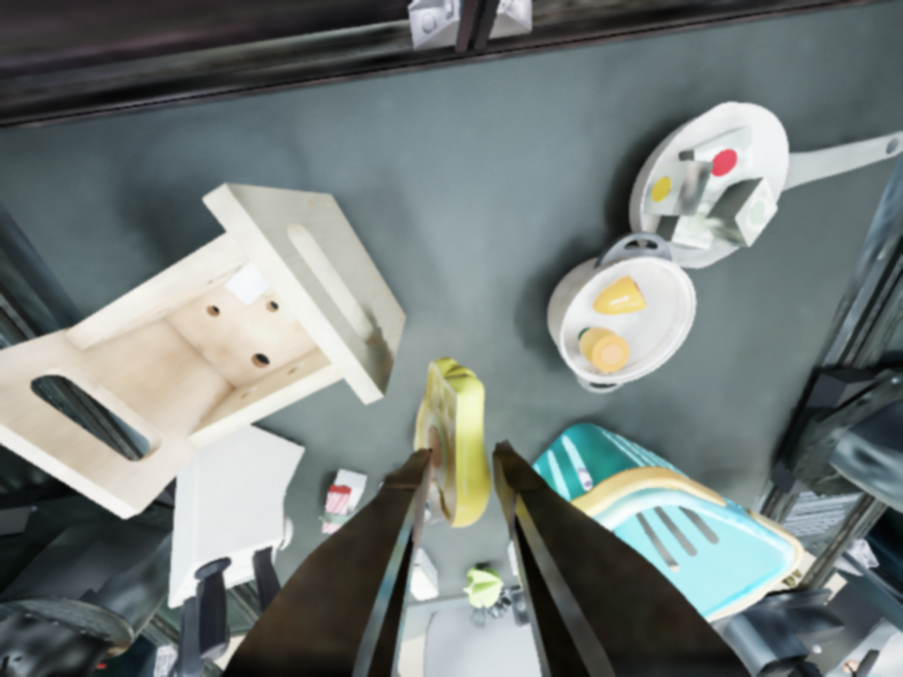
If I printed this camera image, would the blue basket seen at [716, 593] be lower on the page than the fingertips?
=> yes
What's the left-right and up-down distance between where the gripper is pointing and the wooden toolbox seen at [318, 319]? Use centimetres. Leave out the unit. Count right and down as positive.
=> -7.1, -4.3
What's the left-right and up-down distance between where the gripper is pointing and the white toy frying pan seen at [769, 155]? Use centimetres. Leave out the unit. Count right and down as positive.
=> 25.2, -13.1
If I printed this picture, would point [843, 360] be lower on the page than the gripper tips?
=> no
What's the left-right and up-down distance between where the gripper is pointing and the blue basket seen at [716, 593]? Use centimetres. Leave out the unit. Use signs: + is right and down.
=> 29.7, 30.5
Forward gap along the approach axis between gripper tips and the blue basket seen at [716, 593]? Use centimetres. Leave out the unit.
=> 8.3
